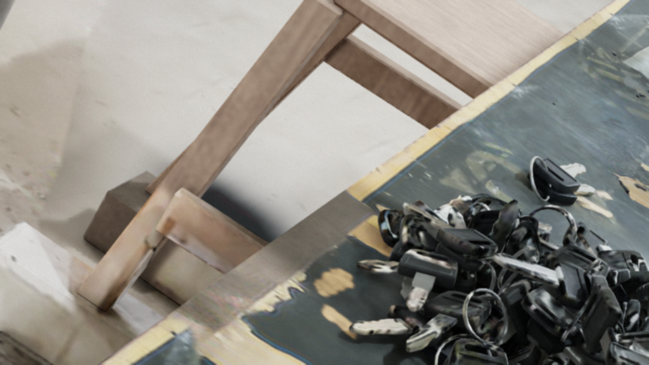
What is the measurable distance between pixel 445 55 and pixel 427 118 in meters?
0.305

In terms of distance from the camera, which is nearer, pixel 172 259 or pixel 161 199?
pixel 161 199

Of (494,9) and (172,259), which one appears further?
(172,259)

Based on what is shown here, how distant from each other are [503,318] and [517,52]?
1.482 m

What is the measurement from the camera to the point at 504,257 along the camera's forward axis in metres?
0.967

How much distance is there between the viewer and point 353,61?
262.3cm

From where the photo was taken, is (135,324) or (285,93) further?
(285,93)

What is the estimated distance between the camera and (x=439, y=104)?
2.606 metres

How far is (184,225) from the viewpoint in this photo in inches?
92.87

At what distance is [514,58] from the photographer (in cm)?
241.1

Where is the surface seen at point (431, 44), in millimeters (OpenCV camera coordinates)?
(111, -142, 2319)

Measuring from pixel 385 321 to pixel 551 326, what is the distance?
7.0 cm

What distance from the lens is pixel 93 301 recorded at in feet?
7.963

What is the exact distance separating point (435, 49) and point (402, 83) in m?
0.298

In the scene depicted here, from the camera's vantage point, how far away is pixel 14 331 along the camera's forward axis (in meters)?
2.453

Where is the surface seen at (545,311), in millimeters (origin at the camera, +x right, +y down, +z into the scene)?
(94, 55, 962)

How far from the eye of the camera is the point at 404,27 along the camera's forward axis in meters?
2.324

